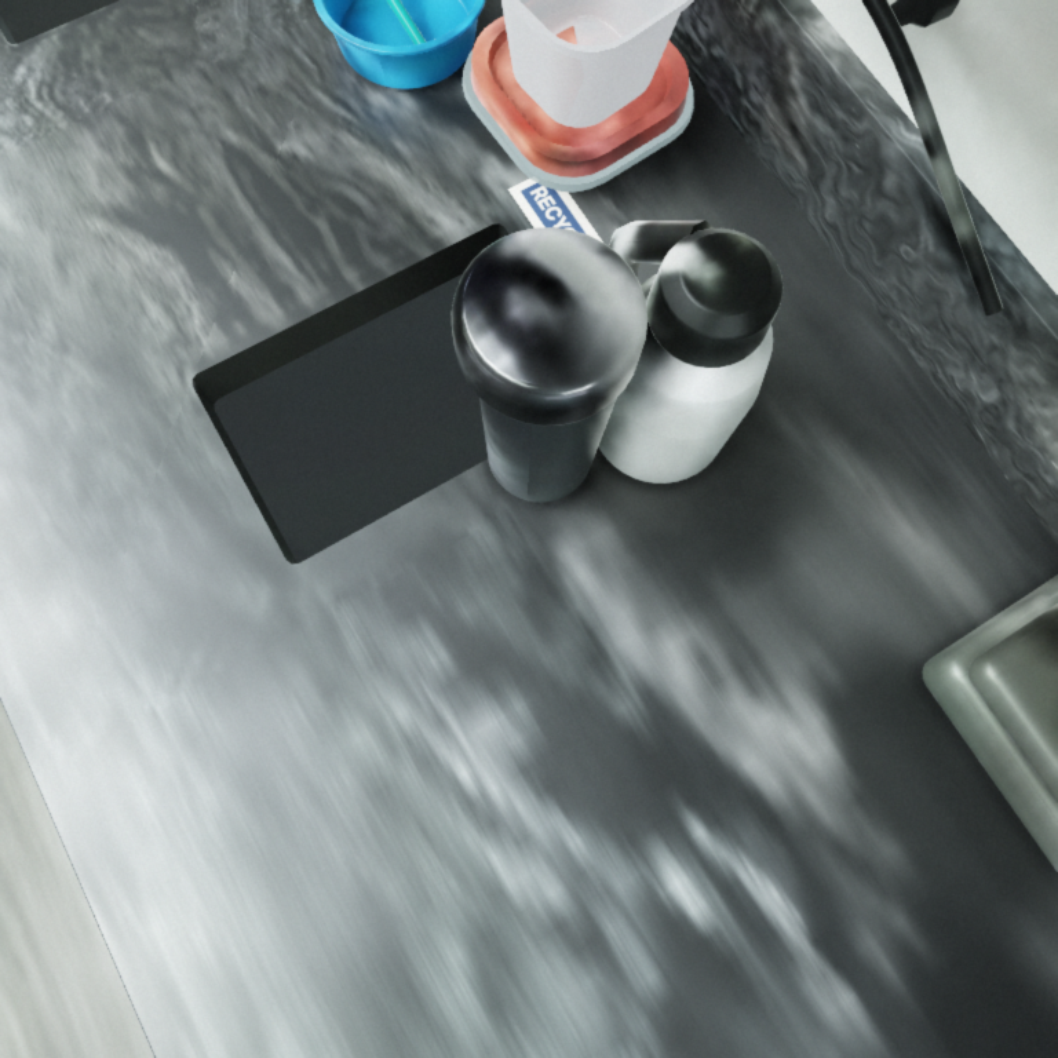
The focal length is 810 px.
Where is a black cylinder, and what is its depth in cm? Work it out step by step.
Position in the image: (558, 327)
Edges: (451, 319), (618, 396)
Apparent size = √((618 − 451)² + (396 − 319)²) = 184 px
Real size ≈ 7.8 cm
Distance = focal length × real size / apparent size = 810 × 7.8 / 184 = 34.3 cm
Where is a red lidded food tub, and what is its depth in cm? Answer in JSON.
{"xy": [510, 110], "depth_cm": 51.0}
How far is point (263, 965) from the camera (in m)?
0.438
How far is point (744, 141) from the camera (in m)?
0.578
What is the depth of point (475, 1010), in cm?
43.4
